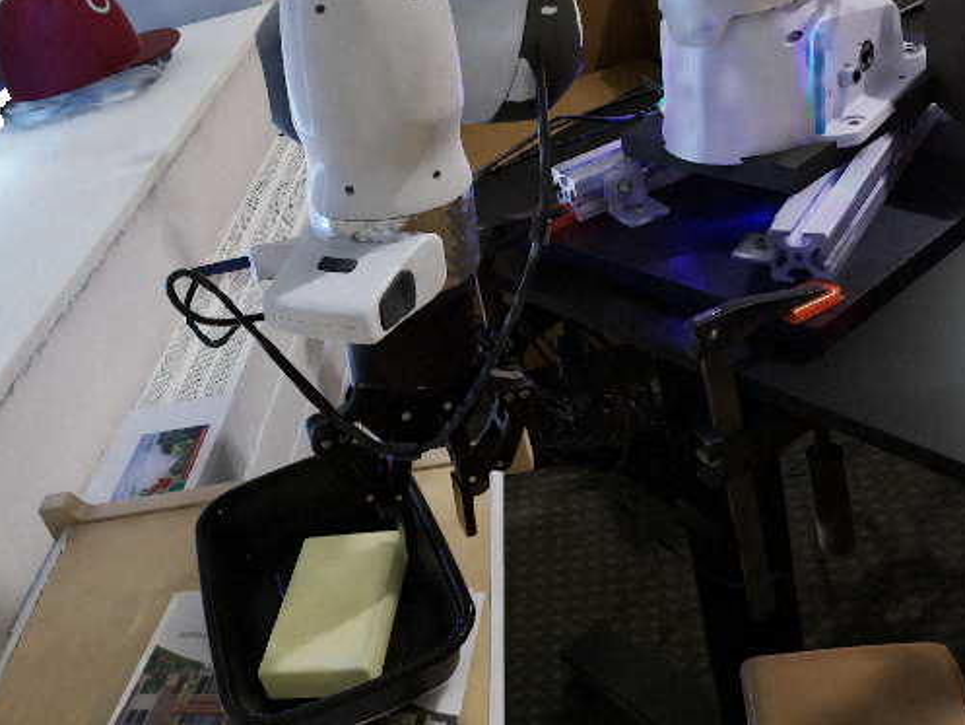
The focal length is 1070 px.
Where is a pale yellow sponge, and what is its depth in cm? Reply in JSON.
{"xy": [356, 586], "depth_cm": 65.2}
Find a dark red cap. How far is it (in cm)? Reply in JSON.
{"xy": [39, 51], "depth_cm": 154.2}
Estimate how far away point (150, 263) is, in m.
1.263
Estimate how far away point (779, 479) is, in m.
0.934
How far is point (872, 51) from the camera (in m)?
0.803
